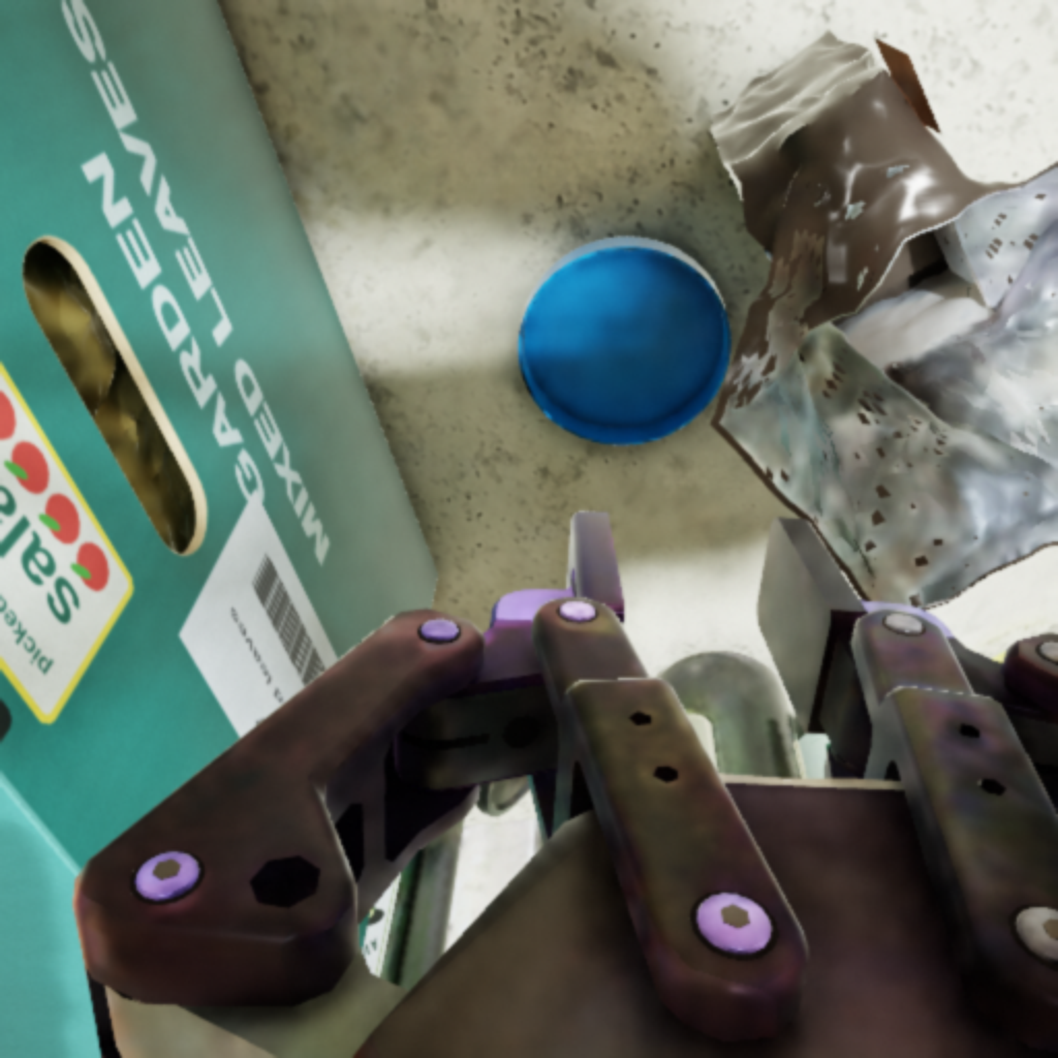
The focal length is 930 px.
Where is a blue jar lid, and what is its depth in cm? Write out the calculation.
Position in the image: (620, 313)
Edge pixels: (519, 340), (730, 340)
Size in the image = 730 - 519 = 211 px
Physical size ≈ 9.7 cm
Depth = focal length × physical size / size in the image = 930 × 9.7 / 211 = 42.8 cm
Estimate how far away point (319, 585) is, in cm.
35.8
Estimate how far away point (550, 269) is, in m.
0.412
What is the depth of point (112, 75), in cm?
28.0
